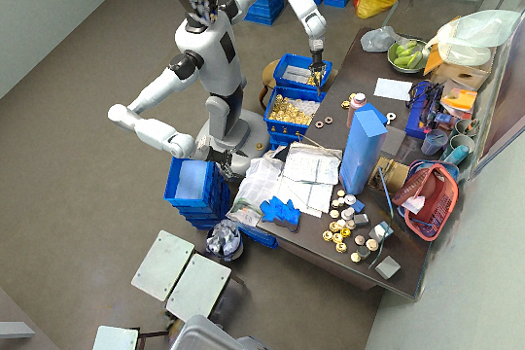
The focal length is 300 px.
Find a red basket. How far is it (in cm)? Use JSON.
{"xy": [414, 197], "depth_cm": 109.1}
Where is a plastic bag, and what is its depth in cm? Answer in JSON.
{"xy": [474, 40], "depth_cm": 129.8}
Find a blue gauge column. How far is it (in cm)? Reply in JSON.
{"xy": [356, 157], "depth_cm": 107.4}
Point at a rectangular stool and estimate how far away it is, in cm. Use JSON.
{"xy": [185, 302], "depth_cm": 158.7}
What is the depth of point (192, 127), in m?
2.64
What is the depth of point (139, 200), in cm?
240.8
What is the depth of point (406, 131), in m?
1.41
